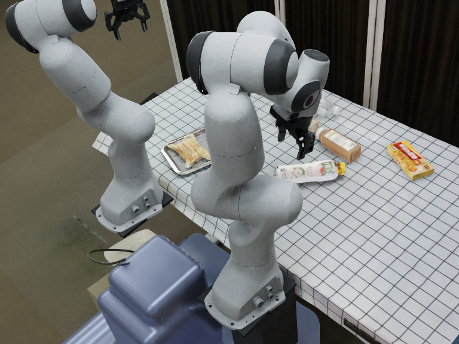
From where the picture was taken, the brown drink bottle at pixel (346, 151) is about 1.7m away.
